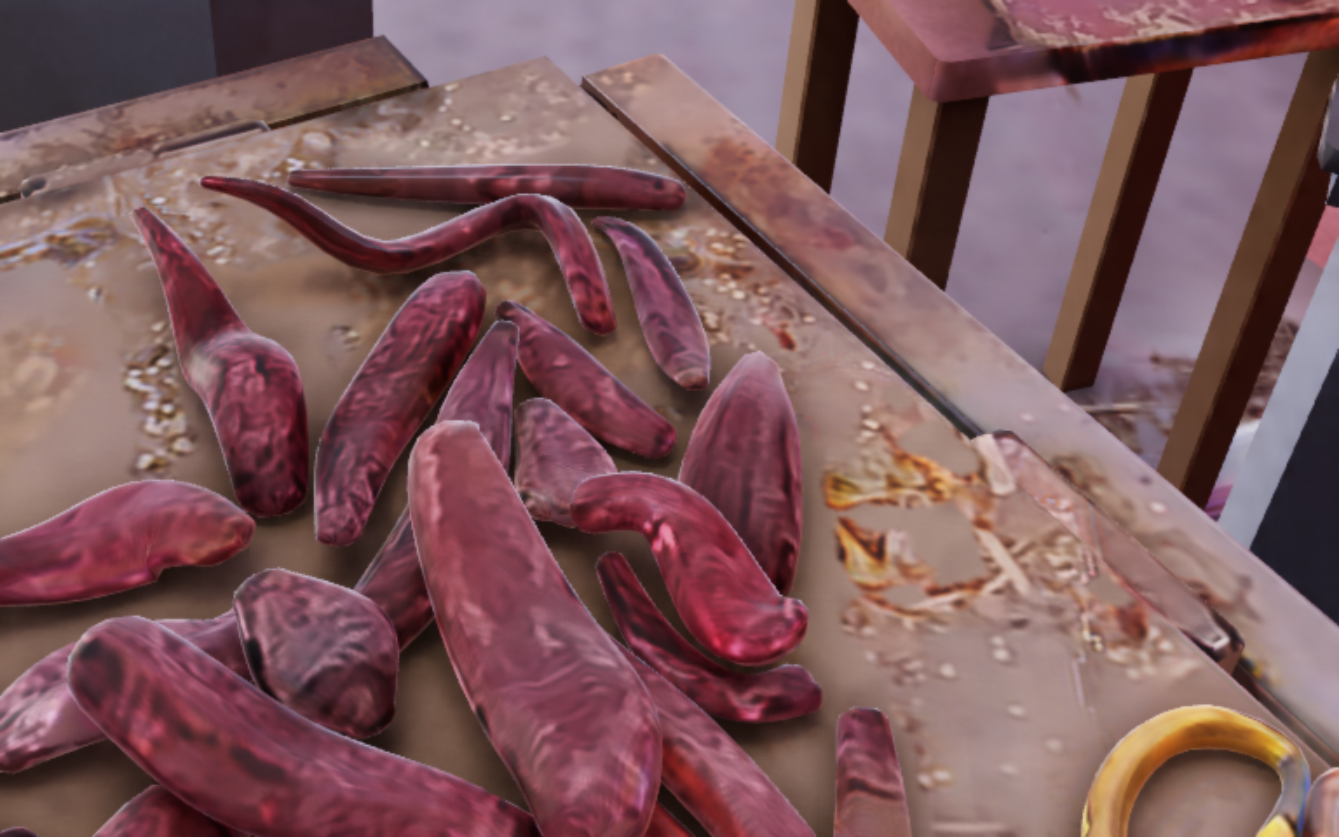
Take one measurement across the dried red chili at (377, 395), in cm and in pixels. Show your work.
Physical size ≈ 2.3 cm
Edge pixels: (352, 381), (421, 422)
Size in the image = sqrt((421 - 352)^2 + (422 - 381)^2) = 80 px
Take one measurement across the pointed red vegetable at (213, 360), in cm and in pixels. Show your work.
Physical size ≈ 2.7 cm
Edge pixels: (183, 373), (265, 338)
Size in the image = sqrt((265 - 183)^2 + (373 - 338)^2) = 89 px
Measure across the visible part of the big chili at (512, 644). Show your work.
Physical size ≈ 3.5 cm
Edge pixels: (457, 675), (583, 605)
Size in the image = sqrt((583 - 457)^2 + (675 - 605)^2) = 144 px
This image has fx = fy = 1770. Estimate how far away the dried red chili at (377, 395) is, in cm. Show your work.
Distance from the camera = focal length * physical size / size in the image = 1770 * 2.3 / 80 = 50.9 cm
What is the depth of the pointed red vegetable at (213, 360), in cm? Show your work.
Distance from the camera = focal length * physical size / size in the image = 1770 * 2.7 / 89 = 53.7 cm
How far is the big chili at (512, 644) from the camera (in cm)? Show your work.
Distance from the camera = focal length * physical size / size in the image = 1770 * 3.5 / 144 = 43.0 cm
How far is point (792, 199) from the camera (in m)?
0.640
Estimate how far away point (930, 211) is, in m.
1.013
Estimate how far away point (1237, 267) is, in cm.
118.1
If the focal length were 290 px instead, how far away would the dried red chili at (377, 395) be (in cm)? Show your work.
Distance from the camera = focal length * physical size / size in the image = 290 * 2.3 / 80 = 8.3 cm
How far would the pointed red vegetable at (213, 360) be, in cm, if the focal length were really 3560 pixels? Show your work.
Distance from the camera = focal length * physical size / size in the image = 3560 * 2.7 / 89 = 108.0 cm
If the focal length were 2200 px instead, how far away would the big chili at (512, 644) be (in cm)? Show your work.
Distance from the camera = focal length * physical size / size in the image = 2200 * 3.5 / 144 = 53.5 cm
